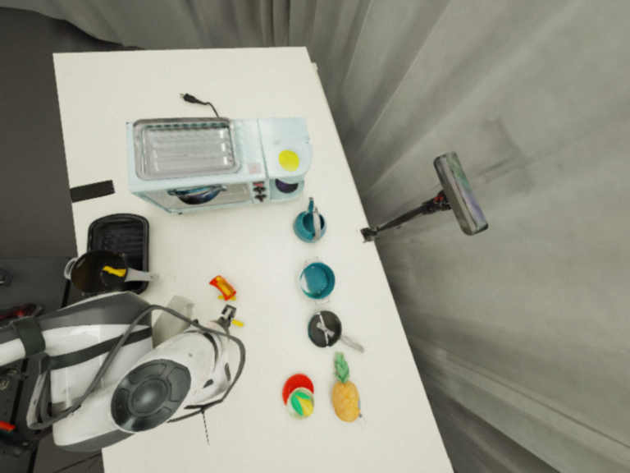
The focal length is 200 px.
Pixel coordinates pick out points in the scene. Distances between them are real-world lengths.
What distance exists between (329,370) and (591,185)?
743 millimetres

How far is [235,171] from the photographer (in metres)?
0.509

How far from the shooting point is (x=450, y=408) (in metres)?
0.940

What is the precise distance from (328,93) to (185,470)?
5.341 ft

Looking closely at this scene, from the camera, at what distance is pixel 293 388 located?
24.08 inches

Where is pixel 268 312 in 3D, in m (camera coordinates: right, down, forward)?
(-0.151, 0.247, 0.648)

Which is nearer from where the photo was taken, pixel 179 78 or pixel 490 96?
pixel 490 96

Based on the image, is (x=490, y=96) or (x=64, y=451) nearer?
(x=490, y=96)

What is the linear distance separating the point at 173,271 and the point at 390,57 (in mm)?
1038

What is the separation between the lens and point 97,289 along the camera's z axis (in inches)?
21.04

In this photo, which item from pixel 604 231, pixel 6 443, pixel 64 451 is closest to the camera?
pixel 604 231

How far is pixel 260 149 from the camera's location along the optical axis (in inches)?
21.14

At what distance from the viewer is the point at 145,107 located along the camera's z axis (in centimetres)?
70.6

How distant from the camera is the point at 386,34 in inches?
26.61

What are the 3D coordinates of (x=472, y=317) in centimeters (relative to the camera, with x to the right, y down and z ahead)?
(49.6, 25.5, 62.8)

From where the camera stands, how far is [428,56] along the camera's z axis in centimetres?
57.3

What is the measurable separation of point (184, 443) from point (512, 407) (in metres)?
0.961

